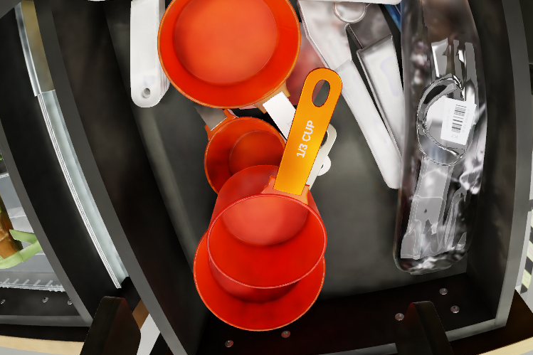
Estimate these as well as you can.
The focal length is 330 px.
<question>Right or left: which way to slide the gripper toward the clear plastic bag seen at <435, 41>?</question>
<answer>right</answer>
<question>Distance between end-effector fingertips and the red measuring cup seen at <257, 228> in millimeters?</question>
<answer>106</answer>
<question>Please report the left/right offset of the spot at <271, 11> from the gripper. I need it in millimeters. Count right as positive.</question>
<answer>2</answer>
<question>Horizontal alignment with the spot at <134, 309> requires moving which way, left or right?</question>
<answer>left</answer>
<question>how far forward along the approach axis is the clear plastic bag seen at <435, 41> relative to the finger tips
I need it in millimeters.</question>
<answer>109</answer>
